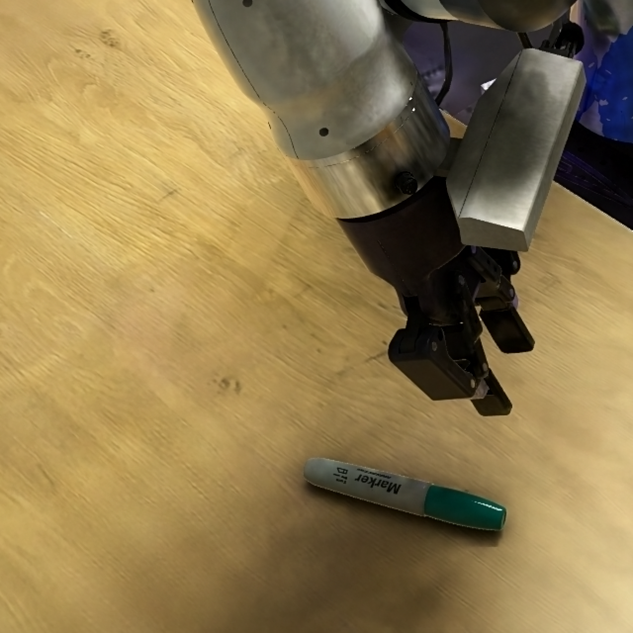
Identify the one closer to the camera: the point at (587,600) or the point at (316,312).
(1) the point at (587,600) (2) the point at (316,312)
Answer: (1) the point at (587,600)
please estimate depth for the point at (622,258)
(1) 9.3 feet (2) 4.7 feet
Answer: (2) 4.7 feet
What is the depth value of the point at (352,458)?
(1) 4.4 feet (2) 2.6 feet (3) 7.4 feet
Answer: (1) 4.4 feet
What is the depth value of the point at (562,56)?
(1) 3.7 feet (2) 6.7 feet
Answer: (1) 3.7 feet
